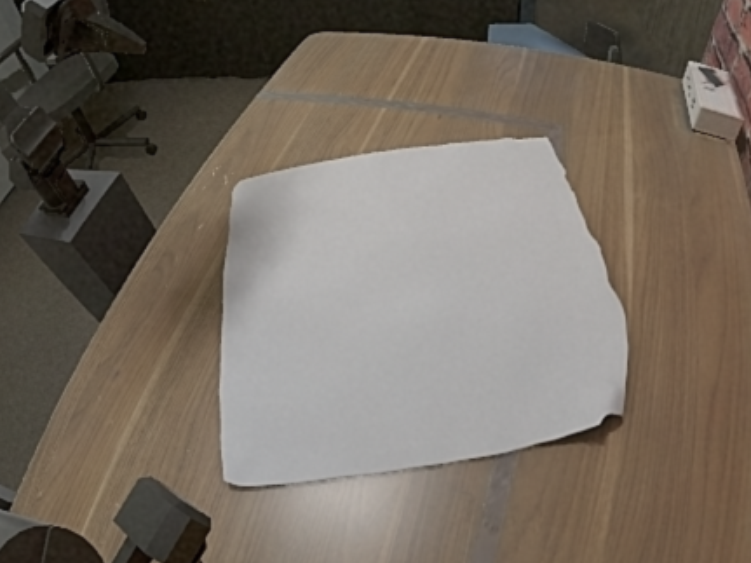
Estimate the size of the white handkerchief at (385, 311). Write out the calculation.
Physical size ≈ 40.0 cm
Edges: (221, 331), (609, 284)
Size in the image = √((609 - 221)² + (331 - 284)²) = 391 px
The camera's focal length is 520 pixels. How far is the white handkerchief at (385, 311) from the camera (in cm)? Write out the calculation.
Depth = focal length × physical size / size in the image = 520 × 40.0 / 391 = 53.2 cm
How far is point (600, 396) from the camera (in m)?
0.426
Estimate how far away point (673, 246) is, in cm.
52.9
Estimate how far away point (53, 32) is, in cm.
29.6
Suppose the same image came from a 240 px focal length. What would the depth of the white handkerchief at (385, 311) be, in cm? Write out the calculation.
Depth = focal length × physical size / size in the image = 240 × 40.0 / 391 = 24.6 cm
